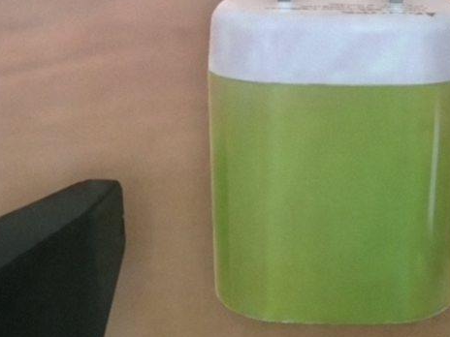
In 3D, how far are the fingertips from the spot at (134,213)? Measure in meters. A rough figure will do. 0.03 m
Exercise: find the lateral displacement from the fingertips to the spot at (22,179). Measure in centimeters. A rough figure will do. 5 cm to the left
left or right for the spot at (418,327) right
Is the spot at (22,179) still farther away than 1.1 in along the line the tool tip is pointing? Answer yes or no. no
